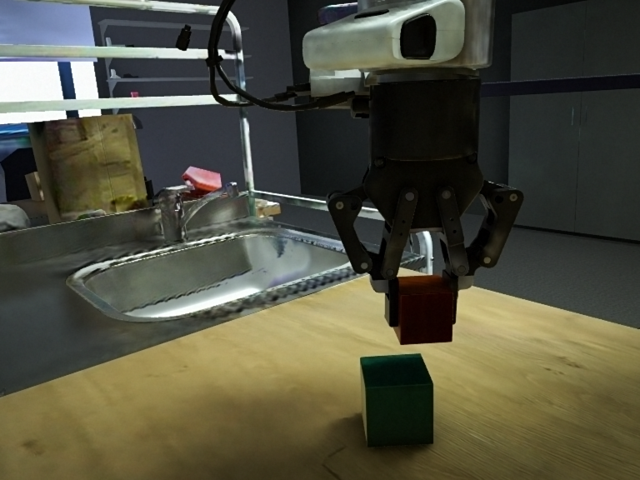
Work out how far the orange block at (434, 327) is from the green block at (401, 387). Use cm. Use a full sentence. The direct distance between the orange block at (434, 327) and the green block at (401, 387) works out to 5.0 cm.
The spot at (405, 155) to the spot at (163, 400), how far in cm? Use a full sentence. distance from the spot at (405, 155) to the spot at (163, 400) is roughly 31.5 cm
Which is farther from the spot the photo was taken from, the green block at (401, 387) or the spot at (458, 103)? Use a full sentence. Out of the green block at (401, 387) and the spot at (458, 103), the one further from the camera is the green block at (401, 387).
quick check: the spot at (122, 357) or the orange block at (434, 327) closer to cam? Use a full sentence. Comparing the spot at (122, 357) and the orange block at (434, 327), the smaller distance from the camera belongs to the orange block at (434, 327).
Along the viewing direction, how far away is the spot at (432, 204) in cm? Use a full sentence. The camera depth at the spot at (432, 204) is 37.5 cm.
